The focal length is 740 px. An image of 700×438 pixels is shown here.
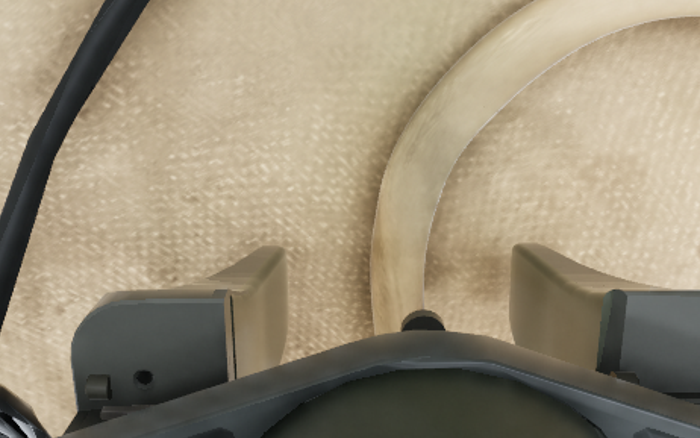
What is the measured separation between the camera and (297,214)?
0.189 m

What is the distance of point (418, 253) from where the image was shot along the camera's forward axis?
175mm

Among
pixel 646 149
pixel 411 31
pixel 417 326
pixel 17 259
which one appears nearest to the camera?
pixel 417 326

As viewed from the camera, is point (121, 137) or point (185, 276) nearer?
point (121, 137)

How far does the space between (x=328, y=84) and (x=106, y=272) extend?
75 millimetres

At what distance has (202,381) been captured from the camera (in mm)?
116

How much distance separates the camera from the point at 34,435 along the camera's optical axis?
6.6 cm

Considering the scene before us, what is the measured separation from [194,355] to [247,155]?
0.072m

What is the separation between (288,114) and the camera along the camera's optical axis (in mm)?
173

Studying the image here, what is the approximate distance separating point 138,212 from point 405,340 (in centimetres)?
10.6

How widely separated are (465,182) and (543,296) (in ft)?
0.141

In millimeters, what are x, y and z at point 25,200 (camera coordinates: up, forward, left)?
(3, 130, 57)

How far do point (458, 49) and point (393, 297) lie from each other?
6.1 cm

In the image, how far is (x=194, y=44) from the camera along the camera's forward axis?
0.516 feet

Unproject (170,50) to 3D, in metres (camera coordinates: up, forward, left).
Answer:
(0.036, 0.157, 0.038)

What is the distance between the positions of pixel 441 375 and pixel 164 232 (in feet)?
0.372

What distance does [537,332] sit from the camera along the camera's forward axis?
16.0cm

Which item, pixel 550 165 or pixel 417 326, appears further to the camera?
pixel 550 165

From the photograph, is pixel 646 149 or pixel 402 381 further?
pixel 646 149

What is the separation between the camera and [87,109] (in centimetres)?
15.9

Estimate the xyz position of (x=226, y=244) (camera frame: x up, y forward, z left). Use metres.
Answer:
(-0.007, 0.192, 0.032)

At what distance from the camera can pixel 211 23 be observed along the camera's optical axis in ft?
0.510

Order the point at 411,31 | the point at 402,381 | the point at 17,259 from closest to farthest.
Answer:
1. the point at 402,381
2. the point at 17,259
3. the point at 411,31
